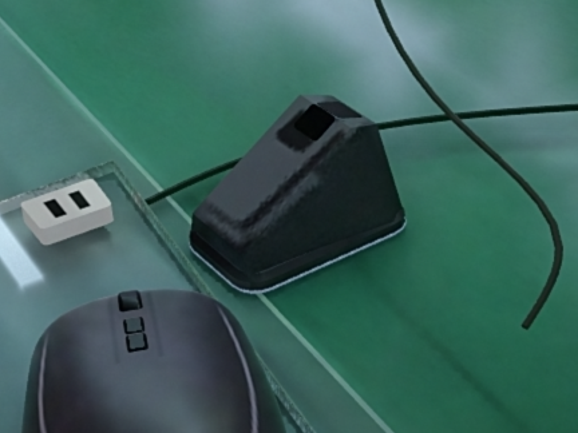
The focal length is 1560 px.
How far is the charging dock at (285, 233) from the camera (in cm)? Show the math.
Physical size ≈ 7.2 cm
Edge pixels: (236, 288), (378, 131)
Apparent size = √((378 - 236)² + (288 - 131)²) = 212 px
Distance from the camera = focal length · physical size / apparent size = 1560 · 7.2 / 212 = 53.0 cm
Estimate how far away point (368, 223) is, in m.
0.531
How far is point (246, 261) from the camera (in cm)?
51.3
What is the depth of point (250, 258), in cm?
51.3
